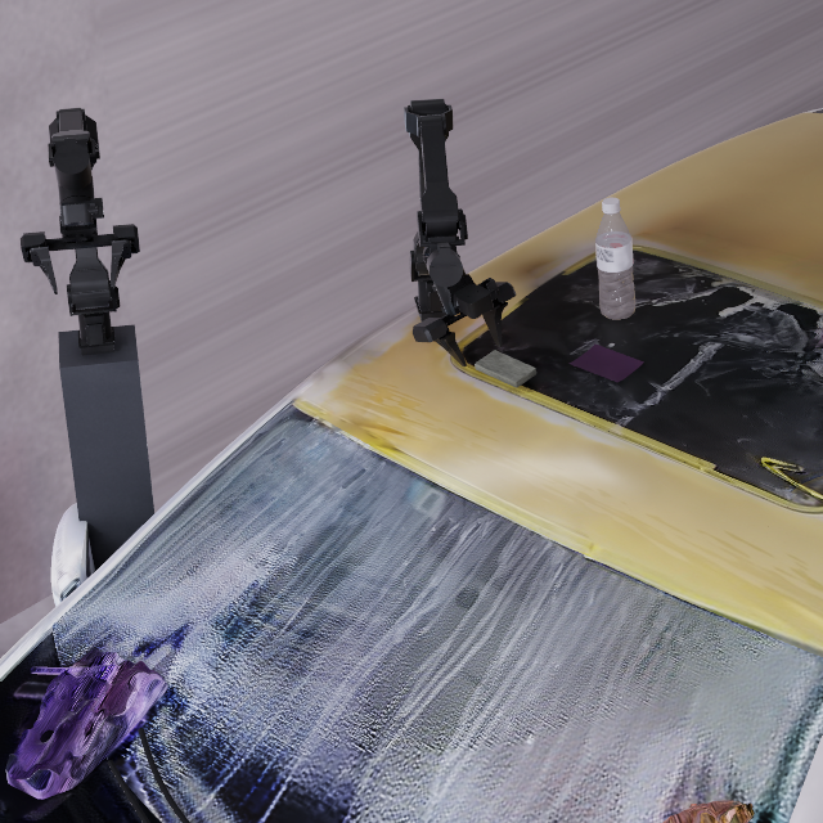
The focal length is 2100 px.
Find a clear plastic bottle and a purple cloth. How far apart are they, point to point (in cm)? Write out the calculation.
Clear plastic bottle: at (617, 233), depth ≈ 368.7 cm
Purple cloth: at (89, 716), depth ≈ 346.1 cm
Gap in the image plane ≈ 120.7 cm
Depth gap = 368.7 − 346.1 = 22.6 cm
Total distance = √(gap in the image plane² + depth gap²) = √(120.7² + 22.6²) = 122.8 cm
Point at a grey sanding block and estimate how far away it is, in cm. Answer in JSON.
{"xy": [499, 364], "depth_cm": 367.9}
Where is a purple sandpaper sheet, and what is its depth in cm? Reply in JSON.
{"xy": [610, 368], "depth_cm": 364.3}
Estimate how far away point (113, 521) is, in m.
3.93
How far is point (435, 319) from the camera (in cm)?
357.9
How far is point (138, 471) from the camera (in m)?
3.88
